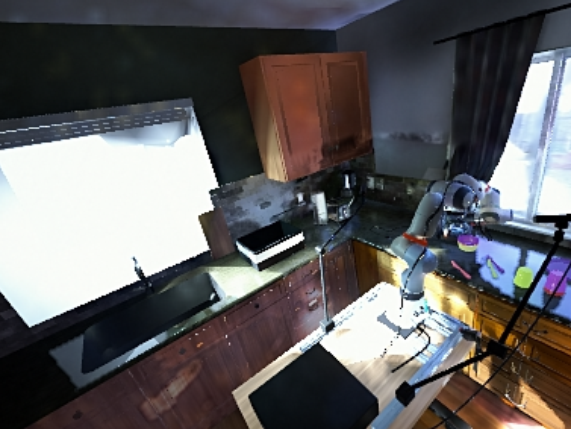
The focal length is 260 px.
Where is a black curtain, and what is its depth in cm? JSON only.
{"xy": [480, 132], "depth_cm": 164.9}
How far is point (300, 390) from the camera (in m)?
1.02
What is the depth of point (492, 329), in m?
1.44
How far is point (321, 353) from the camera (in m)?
1.16
